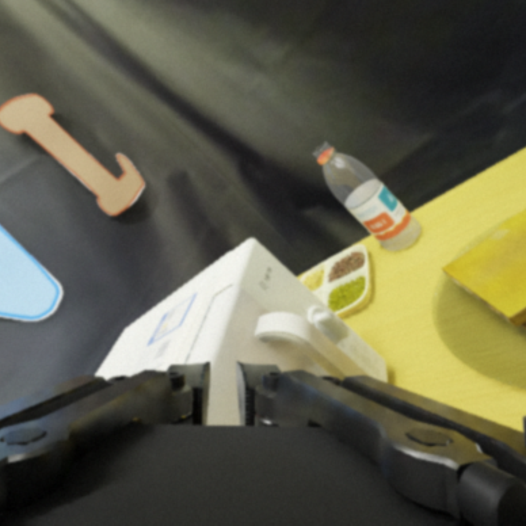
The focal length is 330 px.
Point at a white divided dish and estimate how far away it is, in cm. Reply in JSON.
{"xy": [321, 293], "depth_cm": 61.4}
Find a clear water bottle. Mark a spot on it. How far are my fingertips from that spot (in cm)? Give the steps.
Where the fingertips would meet: at (223, 369), depth ≈ 15.0 cm
Clear water bottle: at (376, 206), depth ≈ 51.3 cm
Ahead = object depth − fingertip depth = 51.3 − 15.0 = 36.3 cm
Right of the fingertips ≈ 24.1 cm
Down from the fingertips ≈ -12.8 cm
Total distance = √(ahead² + right² + down²) = √(36.3² + 24.1² + (-12.8)²) = 45.4 cm
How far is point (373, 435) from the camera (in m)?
0.047
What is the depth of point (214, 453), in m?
0.050
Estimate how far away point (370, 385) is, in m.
0.064
